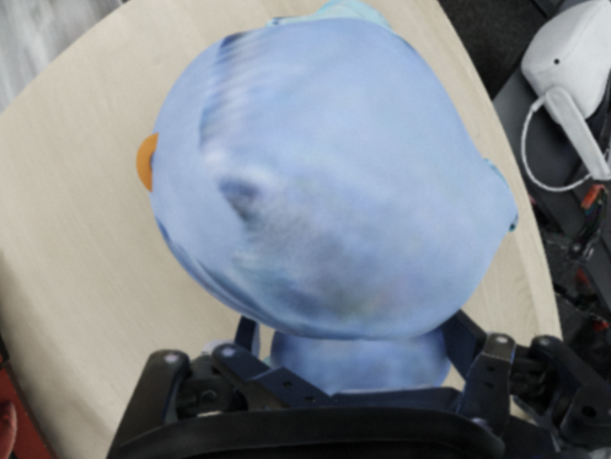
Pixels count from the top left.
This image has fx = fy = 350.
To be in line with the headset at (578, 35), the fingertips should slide 23.8 cm to the right.
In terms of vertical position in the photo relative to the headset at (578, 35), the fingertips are further down.
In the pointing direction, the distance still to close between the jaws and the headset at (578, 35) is 8.6 cm.
